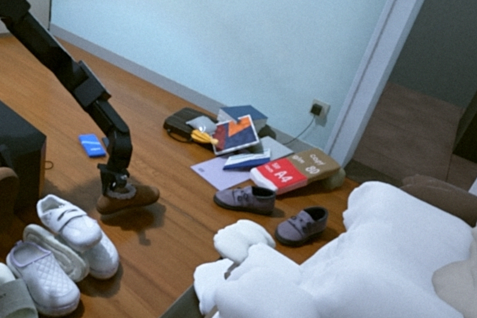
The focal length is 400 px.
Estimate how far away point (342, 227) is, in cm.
166.0
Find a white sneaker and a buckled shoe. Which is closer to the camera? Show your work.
White sneaker: at (72, 227), depth: about 112.1 cm
Buckled shoe: at (265, 203), depth: about 159.1 cm
Comparison: 112.1 < 159.1
Answer: white sneaker
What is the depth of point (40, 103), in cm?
208.7
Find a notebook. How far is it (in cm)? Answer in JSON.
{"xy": [241, 134], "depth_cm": 196.9}
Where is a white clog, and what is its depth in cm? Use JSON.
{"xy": [51, 280], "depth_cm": 106.3}
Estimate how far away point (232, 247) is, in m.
0.611
